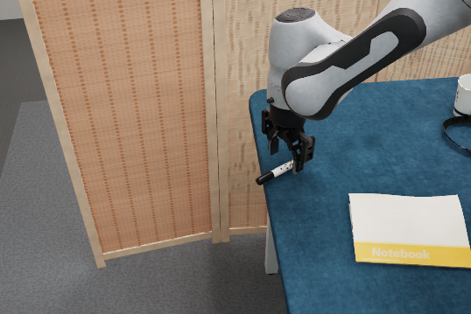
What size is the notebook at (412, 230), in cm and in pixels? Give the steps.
Real span ≈ 21.2 cm
Opposite edges: (352, 229), (466, 231)
Span in the image = √((466 - 352)² + (231 - 229)²) = 114 px
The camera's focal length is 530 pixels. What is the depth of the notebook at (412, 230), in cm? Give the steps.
Depth = focal length × real span / span in the image = 530 × 21.2 / 114 = 98.6 cm
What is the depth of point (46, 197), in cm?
214.4
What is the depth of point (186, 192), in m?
1.741
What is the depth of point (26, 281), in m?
1.847
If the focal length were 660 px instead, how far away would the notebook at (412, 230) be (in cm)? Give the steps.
Depth = focal length × real span / span in the image = 660 × 21.2 / 114 = 122.7 cm
